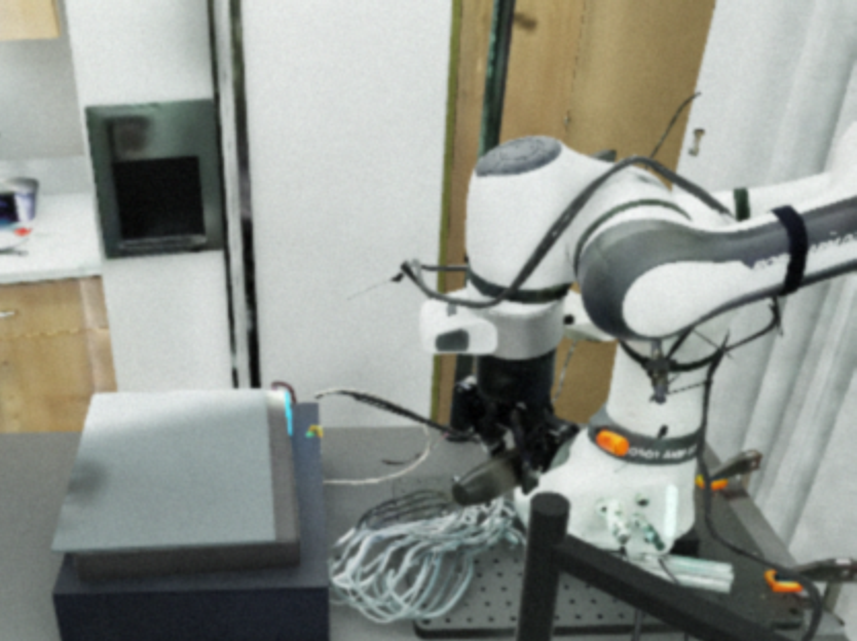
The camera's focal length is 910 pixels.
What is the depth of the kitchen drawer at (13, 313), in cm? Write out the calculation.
Actual size ≈ 14.3 cm
Edges: (10, 283), (16, 336)
Size in pixels = √((16 - 10)² + (336 - 283)²) = 53 px
Distance = focal length · actual size / size in pixels = 910 · 14.3 / 53 = 245.5 cm
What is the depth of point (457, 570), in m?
1.12
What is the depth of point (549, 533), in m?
0.72
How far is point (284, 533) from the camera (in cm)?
99.9
